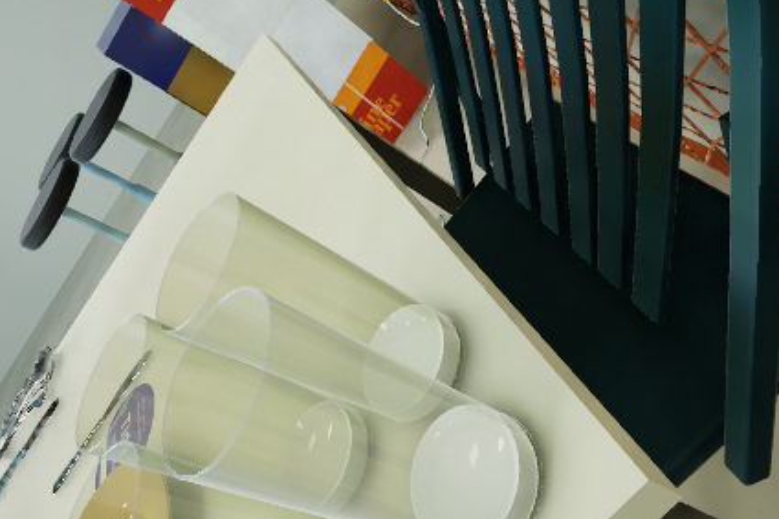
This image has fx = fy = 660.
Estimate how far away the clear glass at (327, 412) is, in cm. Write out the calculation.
Real size ≈ 15.8 cm
Endpoints: (174, 371), (542, 470)
Apparent size = √((542 − 174)² + (470 − 371)²) = 381 px
Distance from the camera = focal length × real size ÷ apparent size = 660 × 15.8 ÷ 381 = 27.4 cm
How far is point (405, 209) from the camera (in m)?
0.452
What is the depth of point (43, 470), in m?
0.857
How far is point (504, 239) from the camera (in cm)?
79.7
